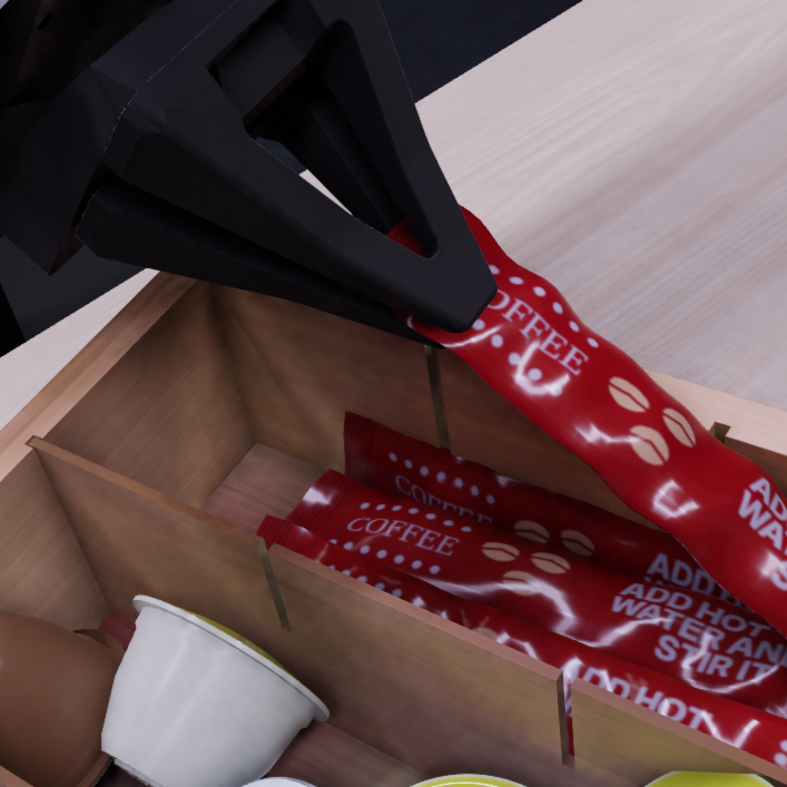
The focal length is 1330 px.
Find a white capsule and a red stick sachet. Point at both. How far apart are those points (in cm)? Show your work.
White capsule: pixel (193, 722), depth ≈ 29.0 cm
Red stick sachet: pixel (576, 375), depth ≈ 26.5 cm
Offset in the image plane ≈ 10.7 cm
Depth offset = 29.0 - 26.5 = 2.5 cm
Straight-line distance = sqrt(offset in the image plane^2 + depth offset^2) = sqrt(10.7^2 + 2.5^2) = 11.0 cm
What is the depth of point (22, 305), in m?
1.081
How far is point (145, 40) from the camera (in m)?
0.237
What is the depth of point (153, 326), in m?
0.339
